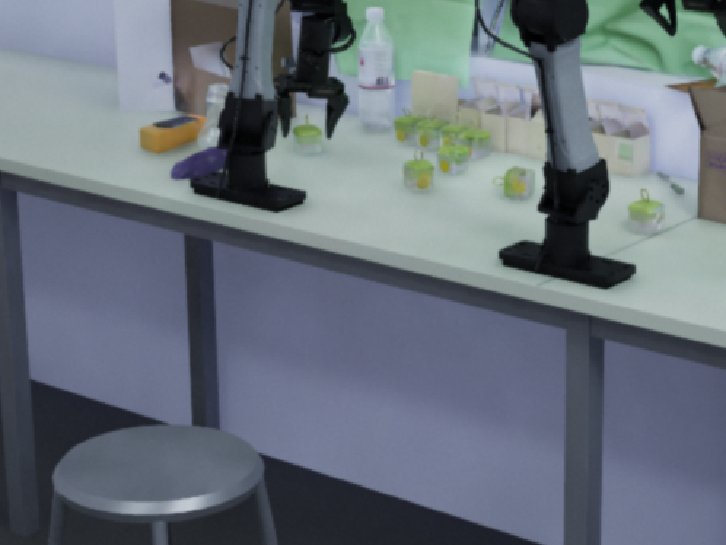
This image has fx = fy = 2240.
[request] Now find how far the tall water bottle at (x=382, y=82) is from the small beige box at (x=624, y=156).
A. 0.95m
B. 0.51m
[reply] B.
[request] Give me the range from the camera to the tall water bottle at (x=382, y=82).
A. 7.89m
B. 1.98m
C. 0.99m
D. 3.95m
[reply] D.
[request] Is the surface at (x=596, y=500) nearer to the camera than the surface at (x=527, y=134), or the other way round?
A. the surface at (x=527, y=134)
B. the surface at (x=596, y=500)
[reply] B.
